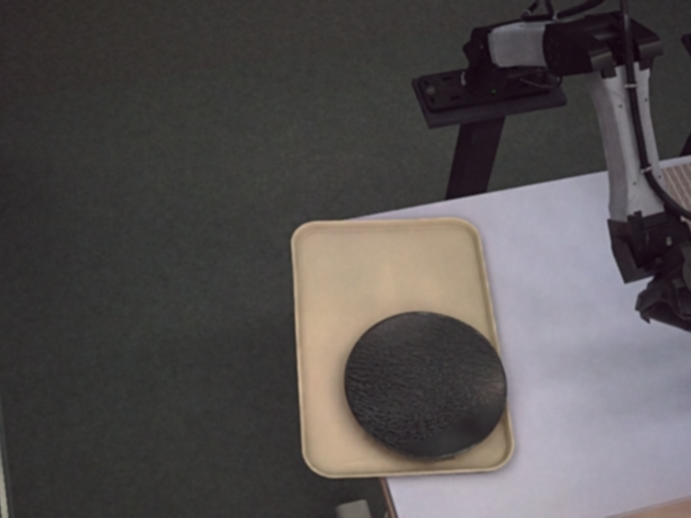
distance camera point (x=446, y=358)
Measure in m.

1.39 m.

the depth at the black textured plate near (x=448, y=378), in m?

1.38 m.

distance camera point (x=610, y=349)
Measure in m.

1.43 m.

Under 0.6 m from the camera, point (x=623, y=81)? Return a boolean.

False

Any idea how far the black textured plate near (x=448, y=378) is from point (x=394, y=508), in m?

0.19 m.

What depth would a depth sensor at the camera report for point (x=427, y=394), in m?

1.37 m.

